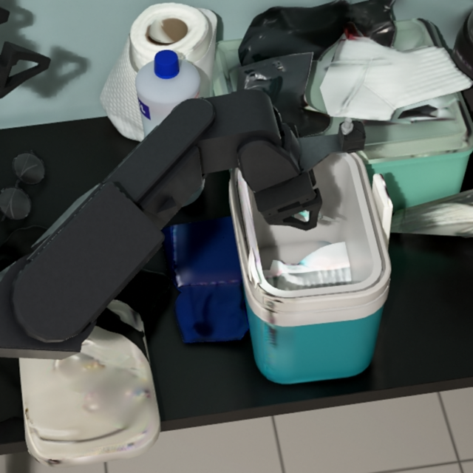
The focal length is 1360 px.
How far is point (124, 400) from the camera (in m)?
1.63
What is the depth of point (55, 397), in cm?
163.0
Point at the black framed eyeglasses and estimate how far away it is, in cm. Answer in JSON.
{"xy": [32, 172], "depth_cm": 191.2}
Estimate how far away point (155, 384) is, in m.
1.70
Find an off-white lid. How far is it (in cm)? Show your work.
Location: (115, 413)
Edges: (22, 405), (154, 385)
Size in the image = sqrt((154 - 22)^2 + (405 - 385)^2) = 134 px
Physical size ≈ 15.9 cm
Depth = focal length * physical size / size in the image = 1360 * 15.9 / 134 = 161.4 cm
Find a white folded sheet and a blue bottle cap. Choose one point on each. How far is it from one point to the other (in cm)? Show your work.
White folded sheet: pixel (391, 76), depth ≈ 183.4 cm
Blue bottle cap: pixel (170, 61), depth ≈ 171.6 cm
Gap across the image ≈ 29.2 cm
Depth gap = 183.4 - 171.6 = 11.8 cm
Straight-line distance = sqrt(gap across the image^2 + depth gap^2) = sqrt(29.2^2 + 11.8^2) = 31.5 cm
